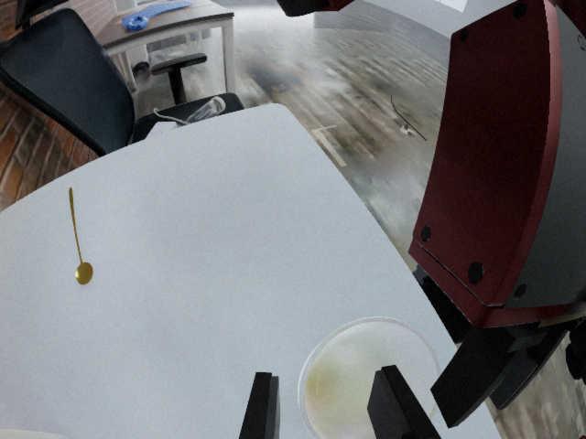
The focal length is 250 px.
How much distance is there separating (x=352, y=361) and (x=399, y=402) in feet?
0.46

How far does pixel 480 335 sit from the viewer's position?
0.267ft

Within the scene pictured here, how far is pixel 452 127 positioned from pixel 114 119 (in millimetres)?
950

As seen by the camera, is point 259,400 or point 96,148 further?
point 96,148

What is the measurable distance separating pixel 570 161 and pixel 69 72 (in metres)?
0.90

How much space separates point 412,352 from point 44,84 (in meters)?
0.81

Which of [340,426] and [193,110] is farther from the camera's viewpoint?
[193,110]

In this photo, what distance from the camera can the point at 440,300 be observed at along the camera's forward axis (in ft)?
1.15

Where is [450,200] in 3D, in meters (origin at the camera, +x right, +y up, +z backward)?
(0.045, 0.005, -0.062)

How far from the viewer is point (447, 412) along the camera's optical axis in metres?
0.08

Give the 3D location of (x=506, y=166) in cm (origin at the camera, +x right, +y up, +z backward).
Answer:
(4.7, 1.2, -4.1)

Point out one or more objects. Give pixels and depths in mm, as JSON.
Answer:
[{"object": "gold long-handled spoon", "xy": [83, 269], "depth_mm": 215}]

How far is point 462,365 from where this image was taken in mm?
86

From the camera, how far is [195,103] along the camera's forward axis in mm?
925

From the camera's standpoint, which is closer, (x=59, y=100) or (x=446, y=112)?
(x=446, y=112)

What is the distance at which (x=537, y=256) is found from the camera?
0.04 metres

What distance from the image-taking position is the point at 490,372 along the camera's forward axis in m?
0.07

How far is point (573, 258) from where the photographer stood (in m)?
0.04
